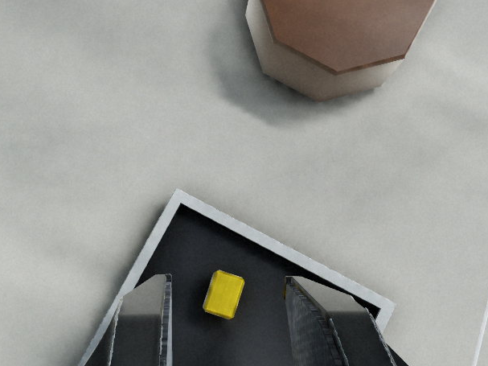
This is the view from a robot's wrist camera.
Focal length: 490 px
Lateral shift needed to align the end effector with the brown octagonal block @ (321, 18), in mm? About 25 mm right, I think.
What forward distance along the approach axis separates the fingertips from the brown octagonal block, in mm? Looks like 49 mm.
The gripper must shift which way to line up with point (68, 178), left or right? Easy: left.
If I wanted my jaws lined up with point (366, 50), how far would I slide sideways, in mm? My estimate is 36 mm right.
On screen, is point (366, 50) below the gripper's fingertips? No.
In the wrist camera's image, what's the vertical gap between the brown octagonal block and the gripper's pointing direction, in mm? It's 48 mm up.
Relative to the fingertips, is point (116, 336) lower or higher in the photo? Point (116, 336) is lower in the photo.
